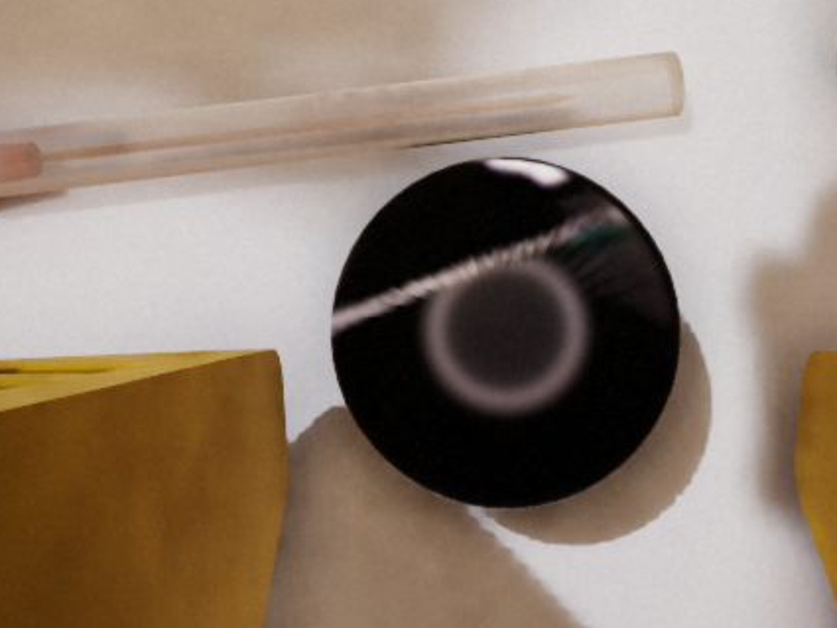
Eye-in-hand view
How wide is the black cap, so I know how far to open the claw? Tell me briefly.
To grasp the black cap, the gripper must open about 0.030 metres.

The black cap — depth? Tell me briefly.
In camera coordinates, the black cap has a depth of 0.070 metres.

